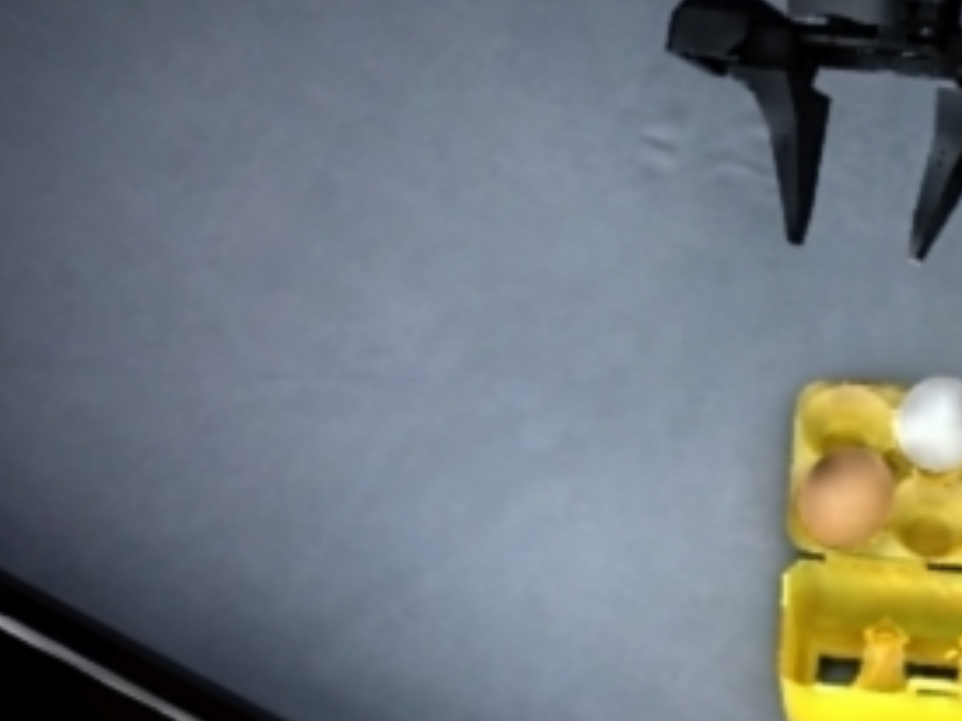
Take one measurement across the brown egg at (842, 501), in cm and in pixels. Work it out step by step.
Physical size ≈ 4.8 cm
Edges: (811, 533), (882, 462)
Apparent size = √((882 - 811)² + (533 - 462)²) = 100 px
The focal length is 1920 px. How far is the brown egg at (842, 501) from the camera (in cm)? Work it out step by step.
Distance = focal length · physical size / apparent size = 1920 · 4.8 / 100 = 92.2 cm
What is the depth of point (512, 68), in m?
1.043
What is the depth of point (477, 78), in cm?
104.0
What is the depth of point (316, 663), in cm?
89.9
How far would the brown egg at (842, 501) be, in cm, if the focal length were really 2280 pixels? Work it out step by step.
Distance = focal length · physical size / apparent size = 2280 · 4.8 / 100 = 109.4 cm
